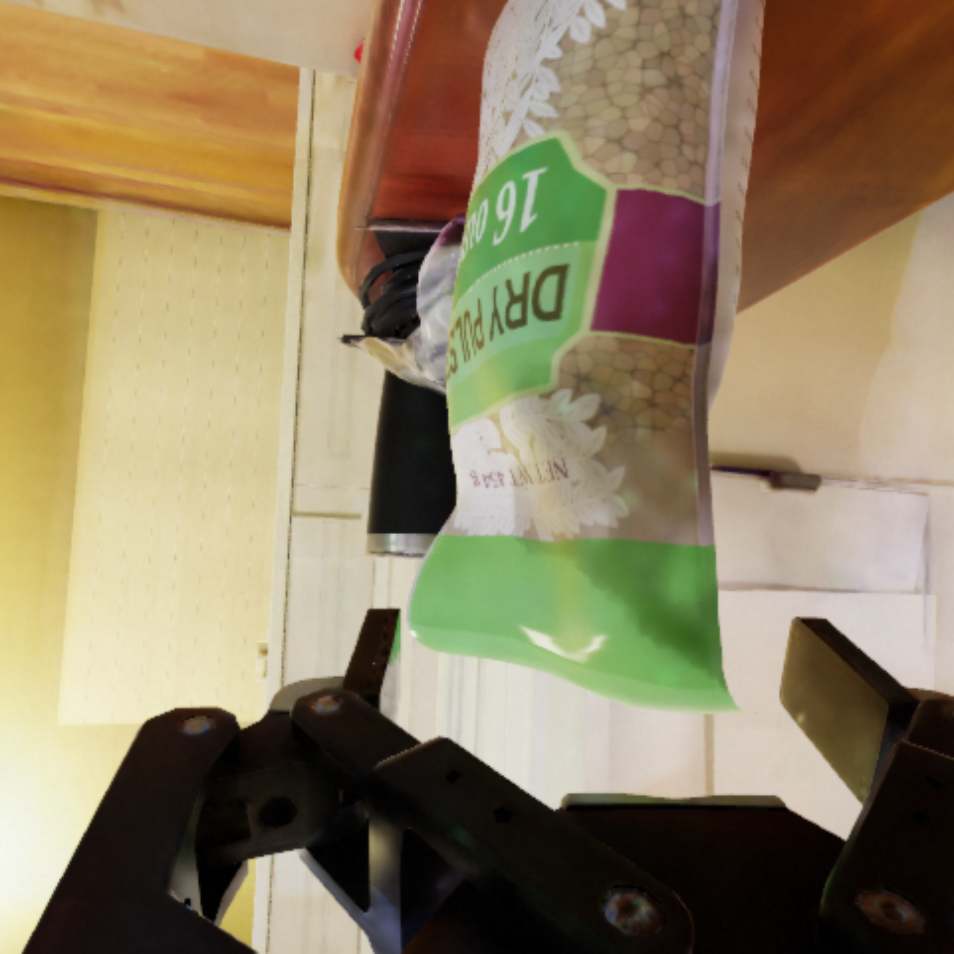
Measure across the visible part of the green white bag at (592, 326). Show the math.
Actual span ≈ 7.2 cm
Edges: (450, 322), (733, 330)
Span in pixels = √((733 − 450)² + (330 − 322)²) = 283 px
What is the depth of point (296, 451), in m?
1.582
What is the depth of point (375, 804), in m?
0.094
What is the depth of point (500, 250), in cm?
17.0
